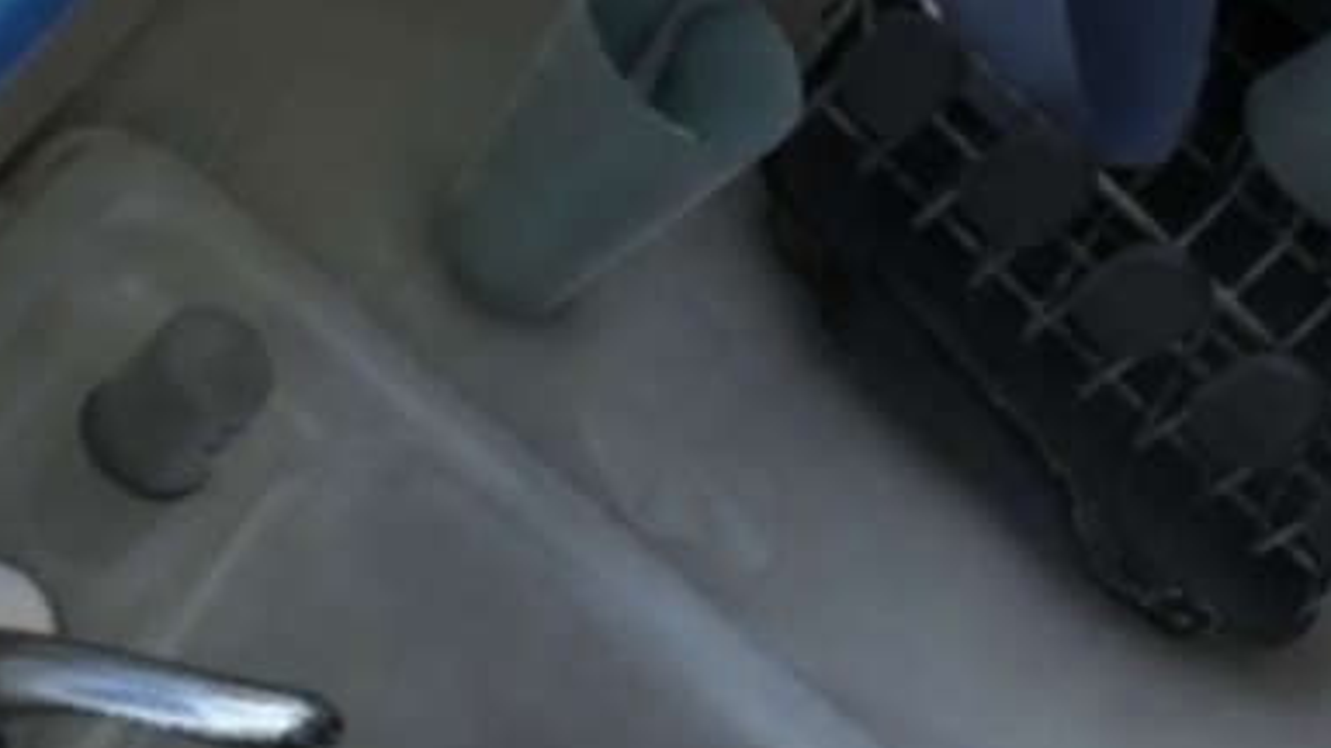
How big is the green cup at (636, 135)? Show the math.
Real size ≈ 13.1 cm
Edge pixels: (526, 314), (719, 3)
Size in the image = √((719 − 526)² + (314 − 3)²) = 366 px
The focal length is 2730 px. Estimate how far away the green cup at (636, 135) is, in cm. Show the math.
Distance = focal length × real size / size in the image = 2730 × 13.1 / 366 = 97.7 cm
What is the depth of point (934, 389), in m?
1.069
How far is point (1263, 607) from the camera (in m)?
1.098
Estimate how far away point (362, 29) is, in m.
1.049
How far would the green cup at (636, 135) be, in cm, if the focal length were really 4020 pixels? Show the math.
Distance = focal length × real size / size in the image = 4020 × 13.1 / 366 = 143.9 cm
